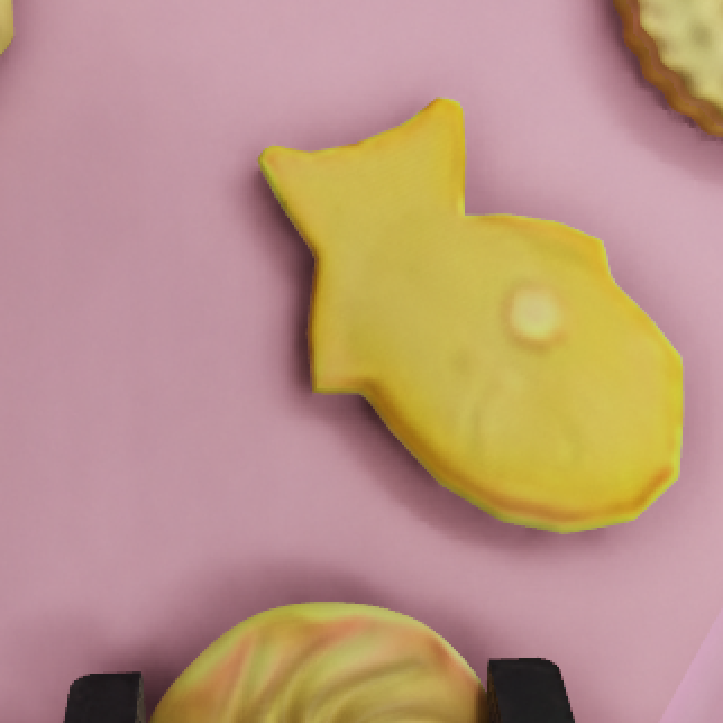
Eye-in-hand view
In the real scene, the point at (32, 557) and the yellow fish-shaped cookie @ (497, 306) are separated by 6.6 cm, point to point.
distance from the point at (308, 63) to the point at (340, 692) is roughly 8.1 cm
The z-distance from the camera to the point at (189, 483) is 20.1 cm.
From the look of it, the yellow fish-shaped cookie @ (497, 306) is 19.1 cm from the camera.
